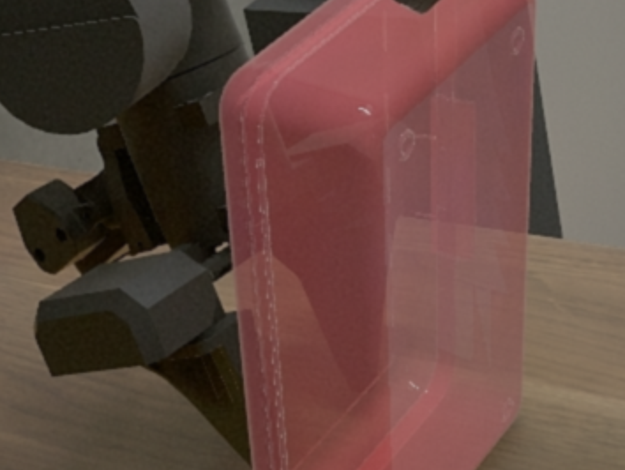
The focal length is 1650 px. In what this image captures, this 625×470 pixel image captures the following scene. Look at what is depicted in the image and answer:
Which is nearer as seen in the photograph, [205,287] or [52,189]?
[205,287]

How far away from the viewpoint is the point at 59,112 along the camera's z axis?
53.8 centimetres

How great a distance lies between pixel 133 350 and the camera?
22.34 inches

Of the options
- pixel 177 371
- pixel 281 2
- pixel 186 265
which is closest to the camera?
pixel 186 265

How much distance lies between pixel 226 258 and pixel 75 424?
159 mm

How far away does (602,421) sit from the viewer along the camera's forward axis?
0.660 meters

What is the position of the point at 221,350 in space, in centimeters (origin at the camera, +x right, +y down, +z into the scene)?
(-3.3, 4.2, 59.5)

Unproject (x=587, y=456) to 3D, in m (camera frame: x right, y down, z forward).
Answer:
(0.107, 0.086, 0.643)

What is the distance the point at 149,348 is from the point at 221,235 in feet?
0.228

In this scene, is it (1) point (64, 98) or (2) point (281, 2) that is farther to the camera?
(2) point (281, 2)

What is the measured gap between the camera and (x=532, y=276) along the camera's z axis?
0.763 m

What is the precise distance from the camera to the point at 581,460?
642mm

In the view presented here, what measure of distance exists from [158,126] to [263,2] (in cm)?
53.9

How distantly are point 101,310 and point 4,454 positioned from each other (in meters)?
0.183

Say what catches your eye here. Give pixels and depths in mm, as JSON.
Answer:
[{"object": "translucent pink container", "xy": [336, 188], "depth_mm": 502}]

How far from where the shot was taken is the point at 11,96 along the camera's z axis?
1.771 ft

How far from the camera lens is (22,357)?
2.602ft

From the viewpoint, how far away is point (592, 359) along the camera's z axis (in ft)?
2.289
